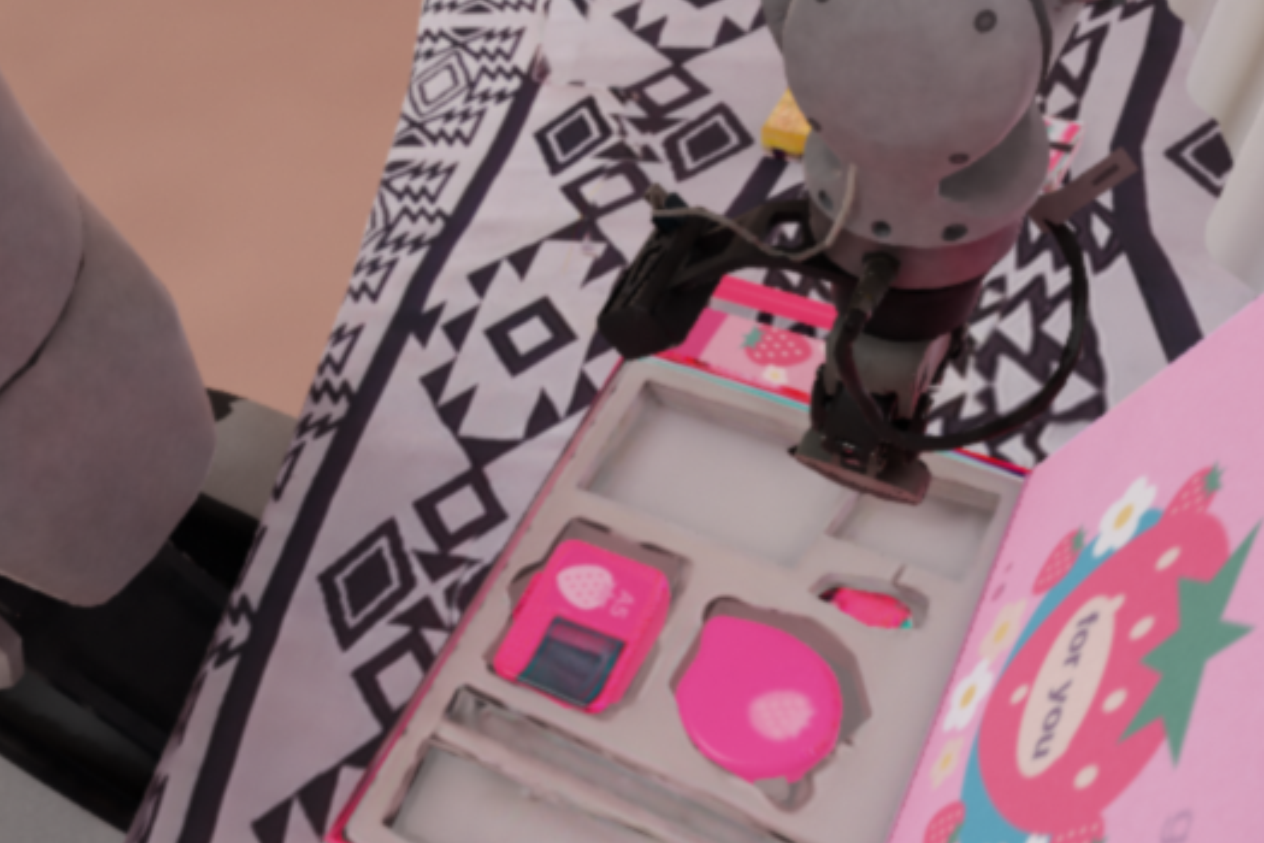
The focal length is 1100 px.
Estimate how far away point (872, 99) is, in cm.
30.8
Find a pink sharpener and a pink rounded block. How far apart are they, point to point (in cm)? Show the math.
Pink sharpener: pixel (566, 615), depth ≈ 55.0 cm
Pink rounded block: pixel (742, 714), depth ≈ 51.1 cm
Offset in the image plane ≈ 9.2 cm
Depth offset = 55.0 - 51.1 = 3.9 cm
Distance = √(offset in the image plane² + depth offset²) = √(9.2² + 3.9²) = 10.0 cm
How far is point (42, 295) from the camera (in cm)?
50.4
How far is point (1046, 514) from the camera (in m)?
0.500
